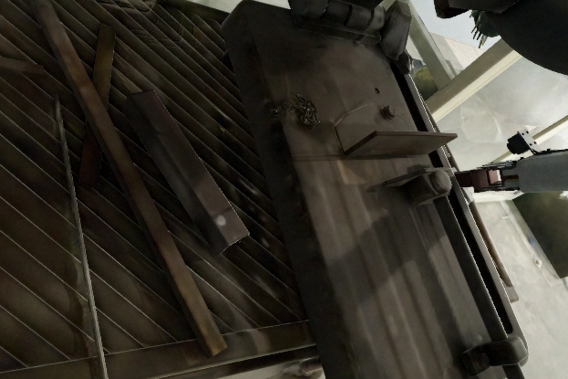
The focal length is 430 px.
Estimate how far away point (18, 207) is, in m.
0.334
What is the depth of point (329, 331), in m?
0.388
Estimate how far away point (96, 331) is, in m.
0.309
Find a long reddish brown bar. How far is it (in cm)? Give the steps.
Pixel: (208, 217)
Endpoints: (132, 93), (234, 246)
Size in the image = sqrt((234 - 132)^2 + (246 - 93)^2) = 184 px
Actual size: about 17.3 cm
Distance from the camera = focal length * actual size / size in the image = 430 * 17.3 / 184 = 40.4 cm
